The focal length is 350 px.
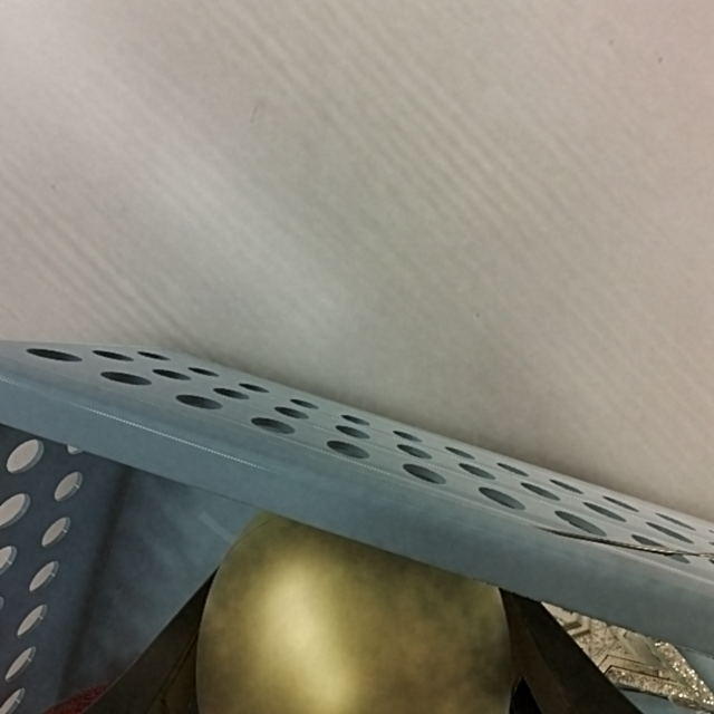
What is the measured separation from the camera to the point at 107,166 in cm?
12.4

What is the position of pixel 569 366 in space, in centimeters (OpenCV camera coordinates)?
(7.1, 0.3, 11.9)

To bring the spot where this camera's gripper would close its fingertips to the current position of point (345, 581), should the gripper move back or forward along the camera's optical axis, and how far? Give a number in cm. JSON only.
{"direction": "back", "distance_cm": 3.9}

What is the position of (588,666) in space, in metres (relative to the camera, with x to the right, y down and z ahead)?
(0.037, 0.050, 0.057)

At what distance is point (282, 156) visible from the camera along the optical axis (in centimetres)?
12.0

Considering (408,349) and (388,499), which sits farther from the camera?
(408,349)

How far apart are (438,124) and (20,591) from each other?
0.189 meters

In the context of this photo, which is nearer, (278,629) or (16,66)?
(278,629)

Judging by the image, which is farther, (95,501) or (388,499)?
(95,501)

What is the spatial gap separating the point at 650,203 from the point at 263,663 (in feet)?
0.513

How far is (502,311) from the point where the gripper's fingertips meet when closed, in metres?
0.091

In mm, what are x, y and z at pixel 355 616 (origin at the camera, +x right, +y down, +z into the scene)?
(0, 35, 48)

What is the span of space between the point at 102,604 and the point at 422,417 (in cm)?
13.6

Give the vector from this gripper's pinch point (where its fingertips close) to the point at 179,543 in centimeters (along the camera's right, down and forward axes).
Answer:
(-6.5, 1.1, 3.7)

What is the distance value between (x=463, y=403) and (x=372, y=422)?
38mm

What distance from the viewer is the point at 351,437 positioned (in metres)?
0.076

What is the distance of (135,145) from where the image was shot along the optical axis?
0.123m

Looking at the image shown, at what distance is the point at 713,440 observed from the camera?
11.7 cm

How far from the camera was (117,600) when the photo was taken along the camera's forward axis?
0.130 meters

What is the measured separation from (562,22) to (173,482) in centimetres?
20.1

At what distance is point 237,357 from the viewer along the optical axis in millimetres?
125

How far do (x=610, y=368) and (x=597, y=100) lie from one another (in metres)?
0.087

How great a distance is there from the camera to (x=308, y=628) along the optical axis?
4.8cm

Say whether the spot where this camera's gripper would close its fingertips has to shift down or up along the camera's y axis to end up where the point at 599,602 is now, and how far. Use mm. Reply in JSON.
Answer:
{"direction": "up", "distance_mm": 31}

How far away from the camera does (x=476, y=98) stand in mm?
116
